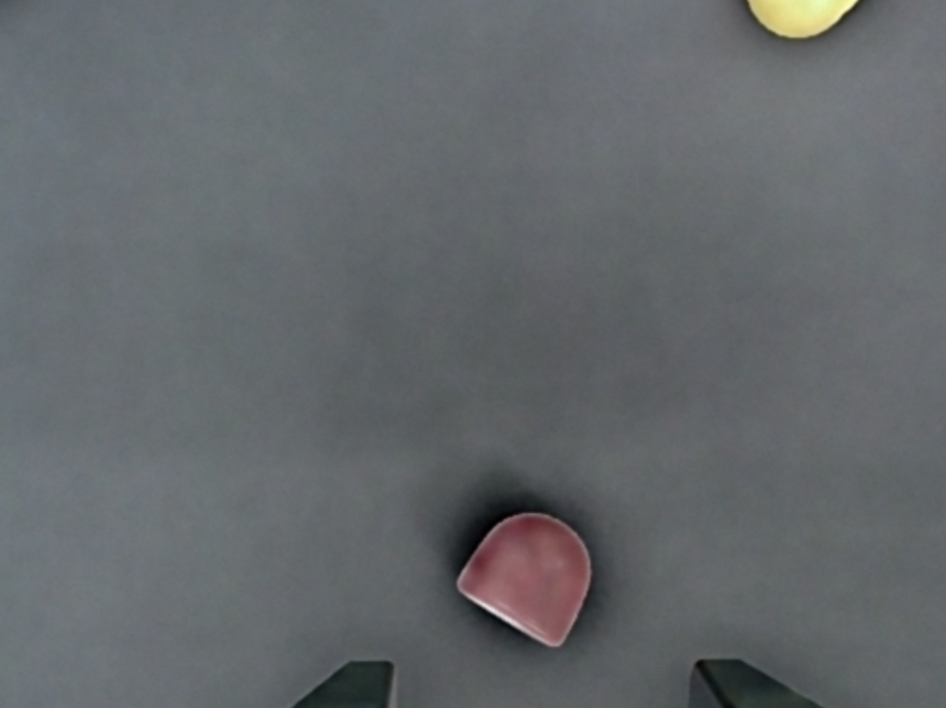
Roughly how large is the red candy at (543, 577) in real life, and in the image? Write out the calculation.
Actual span ≈ 1.2 cm
Edge pixels: (483, 541), (582, 600)
Apparent span = √((582 − 483)² + (600 − 541)²) = 115 px
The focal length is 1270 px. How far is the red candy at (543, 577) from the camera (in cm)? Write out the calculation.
Depth = focal length × actual span ÷ apparent span = 1270 × 1.2 ÷ 115 = 13.3 cm
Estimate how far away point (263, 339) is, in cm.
14.2
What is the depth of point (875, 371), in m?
0.146
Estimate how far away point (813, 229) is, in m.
0.147
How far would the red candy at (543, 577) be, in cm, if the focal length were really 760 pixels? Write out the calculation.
Depth = focal length × actual span ÷ apparent span = 760 × 1.2 ÷ 115 = 7.9 cm
